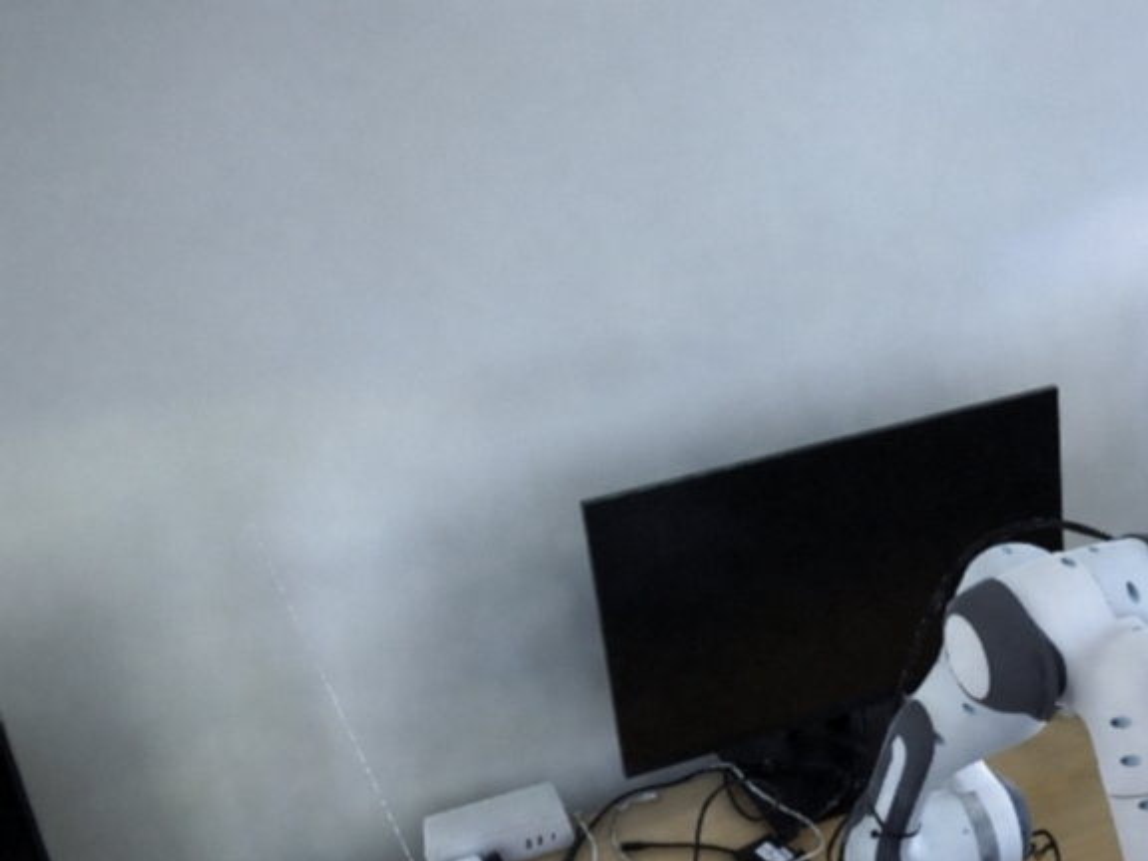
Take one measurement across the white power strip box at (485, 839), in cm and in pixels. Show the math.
Physical size: about 17.9 cm
Endpoints: (426, 857), (565, 816)
Apparent size = sqrt((565 - 426)^2 + (857 - 816)^2) = 145 px
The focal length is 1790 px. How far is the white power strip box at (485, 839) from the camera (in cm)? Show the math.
Depth = focal length * physical size / apparent size = 1790 * 17.9 / 145 = 221.0 cm
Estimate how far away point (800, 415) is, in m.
2.29
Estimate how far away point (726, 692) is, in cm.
218.1
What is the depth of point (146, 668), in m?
2.08
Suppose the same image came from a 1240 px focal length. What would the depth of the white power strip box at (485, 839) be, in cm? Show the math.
Depth = focal length * physical size / apparent size = 1240 * 17.9 / 145 = 153.1 cm
